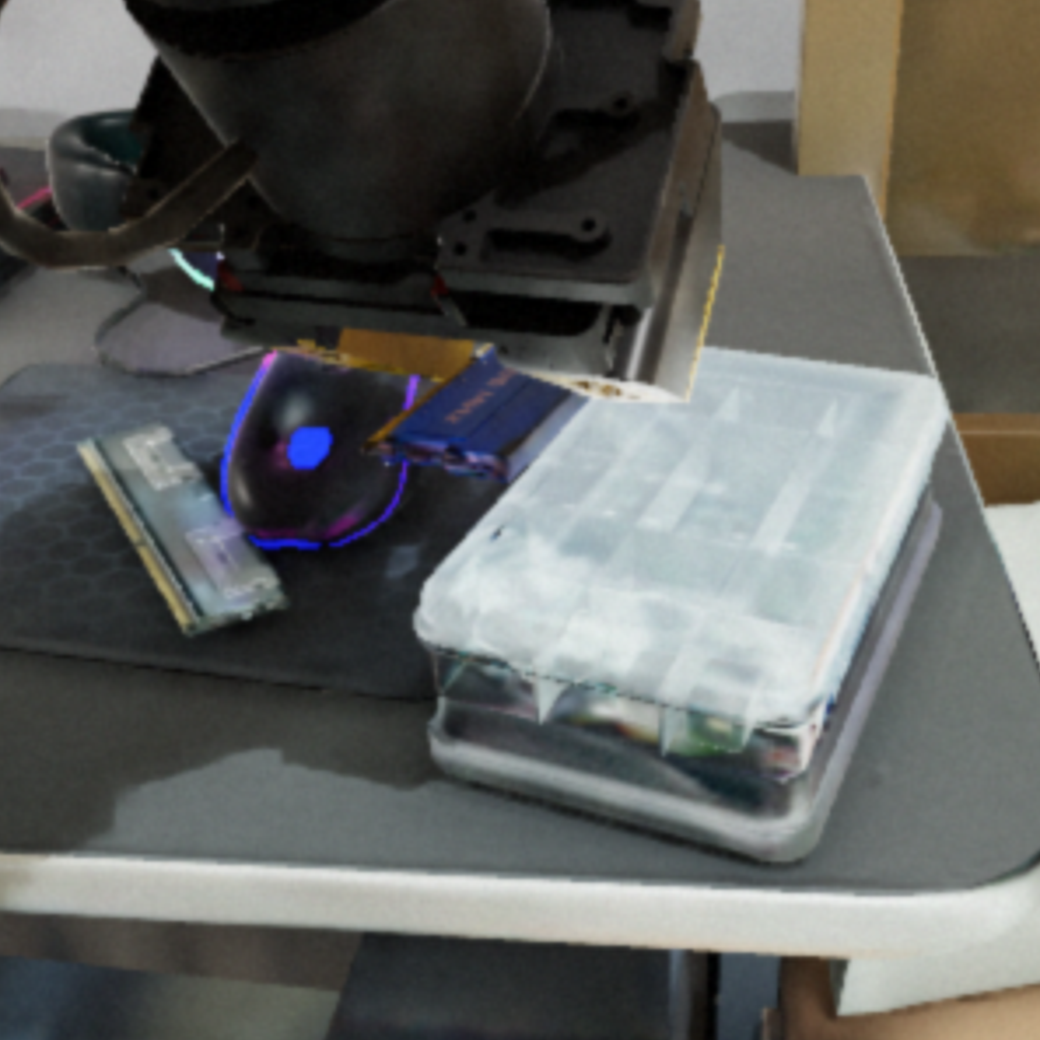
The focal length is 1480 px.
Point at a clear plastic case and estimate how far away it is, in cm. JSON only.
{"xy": [723, 642], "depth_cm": 30.5}
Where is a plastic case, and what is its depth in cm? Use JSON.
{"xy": [555, 751], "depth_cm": 33.0}
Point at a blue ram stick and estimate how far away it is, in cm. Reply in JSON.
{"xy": [481, 428], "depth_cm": 30.1}
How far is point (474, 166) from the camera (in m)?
0.231
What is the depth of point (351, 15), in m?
0.199
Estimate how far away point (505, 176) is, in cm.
23.8
